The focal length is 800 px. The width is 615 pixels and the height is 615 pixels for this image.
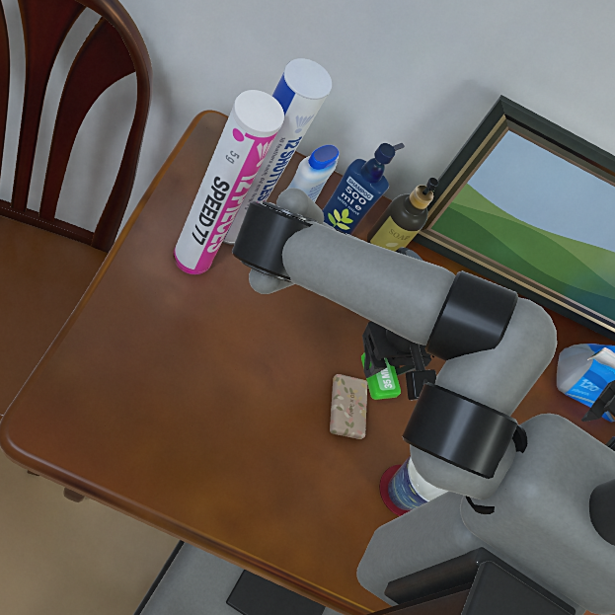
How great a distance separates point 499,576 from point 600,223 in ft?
2.695

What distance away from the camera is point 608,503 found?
27.86 inches

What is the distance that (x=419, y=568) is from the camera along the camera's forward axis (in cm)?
90.9

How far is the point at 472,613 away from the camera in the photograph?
75.1cm

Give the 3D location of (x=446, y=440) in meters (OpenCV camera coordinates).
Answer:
(0.128, 0.122, 0.730)

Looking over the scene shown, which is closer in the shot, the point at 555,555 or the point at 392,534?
the point at 555,555

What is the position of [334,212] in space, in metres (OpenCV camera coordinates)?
(0.047, -0.169, 1.425)

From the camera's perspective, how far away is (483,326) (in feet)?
2.429

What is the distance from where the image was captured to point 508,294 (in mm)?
758

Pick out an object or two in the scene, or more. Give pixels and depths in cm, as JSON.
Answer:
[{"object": "small flat beige box", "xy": [350, 395], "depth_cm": 131.5}, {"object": "white toiletry bottle", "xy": [305, 178], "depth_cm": 129.9}, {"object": "white pink shuttlecock tube", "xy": [205, 216], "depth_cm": 119.5}]

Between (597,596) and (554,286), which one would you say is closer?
(597,596)

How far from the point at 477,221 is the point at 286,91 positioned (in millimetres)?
535

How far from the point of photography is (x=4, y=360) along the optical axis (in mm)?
1504

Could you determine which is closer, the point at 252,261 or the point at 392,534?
the point at 252,261

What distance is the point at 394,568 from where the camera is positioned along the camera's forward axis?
0.950 metres

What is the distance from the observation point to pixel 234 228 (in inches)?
53.09

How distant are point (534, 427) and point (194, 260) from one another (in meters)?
0.691

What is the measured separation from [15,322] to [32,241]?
189mm
